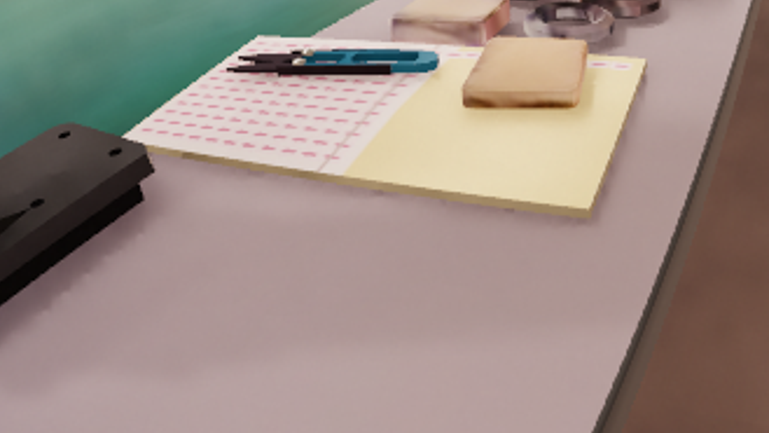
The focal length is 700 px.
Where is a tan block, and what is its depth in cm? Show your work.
Pixel: (452, 10)
Edge pixels: (388, 19), (509, 19)
Span in the image = 509 - 388 = 121 px
True span ≈ 6.7 cm
Distance = focal length * true span / span in the image = 700 * 6.7 / 121 = 38.8 cm
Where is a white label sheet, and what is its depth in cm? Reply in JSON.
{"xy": [220, 113], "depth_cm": 30.6}
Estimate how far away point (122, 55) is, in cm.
47.1
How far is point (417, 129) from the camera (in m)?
0.281
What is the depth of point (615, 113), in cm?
28.5
